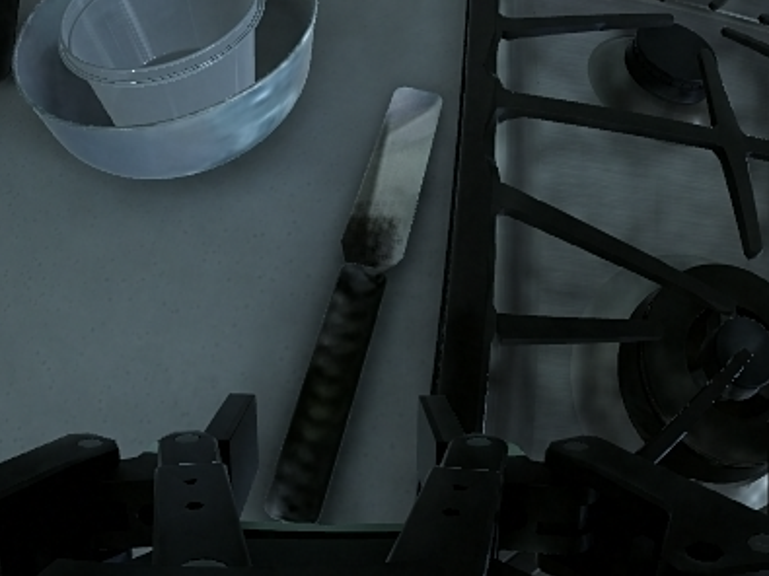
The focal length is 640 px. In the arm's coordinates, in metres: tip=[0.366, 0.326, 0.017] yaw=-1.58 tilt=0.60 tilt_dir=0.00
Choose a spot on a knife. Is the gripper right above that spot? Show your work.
Knife: pixel (337, 368)
Where the gripper would land: (345, 493)
Offset right in the picture ~ -0.003 m
Offset up in the picture ~ 0.053 m
Picture right, in the arm's axes = (cos(yaw), sin(yaw)) = (cos(-1.58), sin(-1.58)) = (-0.009, -1.000)
Picture up, in the arm's axes = (-sin(yaw), cos(yaw)) = (1.000, -0.009)
Move = offset right * picture right + offset up * picture up = -0.003 * (-0.009, -1.000) + 0.053 * (1.000, -0.009) = (0.053, 0.003) m
Goal = tip + move = (0.366, 0.326) + (0.053, 0.003) = (0.419, 0.329) m
Distance to move = sqrt(0.053**2 + 0.003**2) = 0.053 m
Lined up (within 0.02 m)? 0.053 >= 0.02, so no
